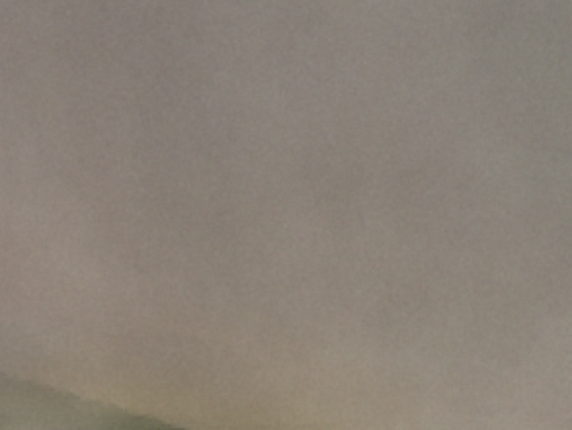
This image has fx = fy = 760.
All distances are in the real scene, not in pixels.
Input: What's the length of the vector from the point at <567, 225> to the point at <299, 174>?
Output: 1in
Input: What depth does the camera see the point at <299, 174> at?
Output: 3in
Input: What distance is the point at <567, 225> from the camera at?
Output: 3in
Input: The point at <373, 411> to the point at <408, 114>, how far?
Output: 2in
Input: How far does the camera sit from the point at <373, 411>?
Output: 4in
